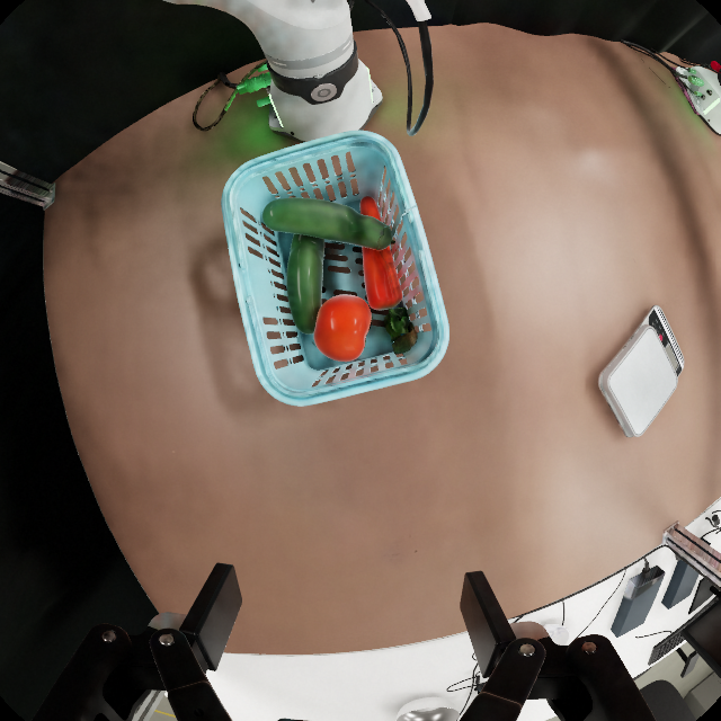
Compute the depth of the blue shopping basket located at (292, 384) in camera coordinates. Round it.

Approximately 0.36 m

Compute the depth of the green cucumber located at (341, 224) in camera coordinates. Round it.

Approximately 0.39 m

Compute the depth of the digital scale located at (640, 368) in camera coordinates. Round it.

Approximately 0.42 m

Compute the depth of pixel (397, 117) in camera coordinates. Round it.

Approximately 0.45 m

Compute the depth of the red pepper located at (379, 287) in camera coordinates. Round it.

Approximately 0.42 m

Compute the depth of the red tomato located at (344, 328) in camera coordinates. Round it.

Approximately 0.38 m

